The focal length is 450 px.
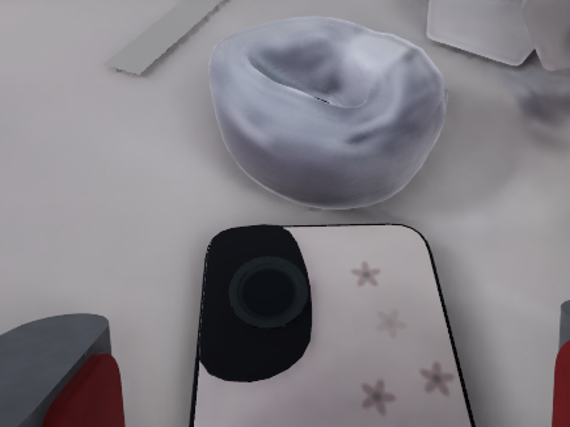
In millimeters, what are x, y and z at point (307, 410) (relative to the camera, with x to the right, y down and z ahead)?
(6, 52, 119)

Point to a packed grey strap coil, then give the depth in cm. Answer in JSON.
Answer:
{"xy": [358, 79], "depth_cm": 18.0}

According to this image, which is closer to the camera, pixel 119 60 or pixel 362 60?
pixel 362 60

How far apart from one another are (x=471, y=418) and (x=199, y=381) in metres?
0.073

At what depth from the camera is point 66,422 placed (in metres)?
0.063

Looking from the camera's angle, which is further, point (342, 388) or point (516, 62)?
point (516, 62)

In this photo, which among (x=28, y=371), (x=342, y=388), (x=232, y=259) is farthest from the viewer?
(x=232, y=259)

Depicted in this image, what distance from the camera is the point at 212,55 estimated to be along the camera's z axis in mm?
180

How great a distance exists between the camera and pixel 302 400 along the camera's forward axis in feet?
0.396

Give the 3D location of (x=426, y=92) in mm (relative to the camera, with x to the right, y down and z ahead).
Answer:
(51, -43, 163)

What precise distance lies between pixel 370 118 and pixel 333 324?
7.3 cm

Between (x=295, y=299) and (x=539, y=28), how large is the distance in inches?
6.42

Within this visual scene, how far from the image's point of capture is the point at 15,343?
0.267ft

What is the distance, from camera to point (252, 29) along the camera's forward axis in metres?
0.194

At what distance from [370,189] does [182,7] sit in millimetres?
177

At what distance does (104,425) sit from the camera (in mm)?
77

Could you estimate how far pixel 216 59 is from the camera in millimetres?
177

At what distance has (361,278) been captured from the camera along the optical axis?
0.142 m

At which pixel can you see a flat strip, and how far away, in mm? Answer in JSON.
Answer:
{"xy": [176, 28], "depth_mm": 249}
